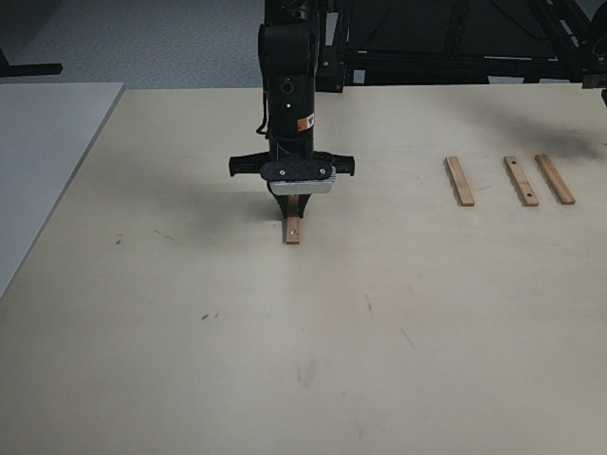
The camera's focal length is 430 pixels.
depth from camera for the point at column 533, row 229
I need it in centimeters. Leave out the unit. 59
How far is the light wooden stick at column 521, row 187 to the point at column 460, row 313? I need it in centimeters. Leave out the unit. 25
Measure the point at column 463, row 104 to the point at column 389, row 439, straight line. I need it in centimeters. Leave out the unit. 63
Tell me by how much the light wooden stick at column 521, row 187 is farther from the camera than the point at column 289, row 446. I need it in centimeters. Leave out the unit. 23
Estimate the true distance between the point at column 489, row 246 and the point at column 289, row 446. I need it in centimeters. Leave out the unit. 36
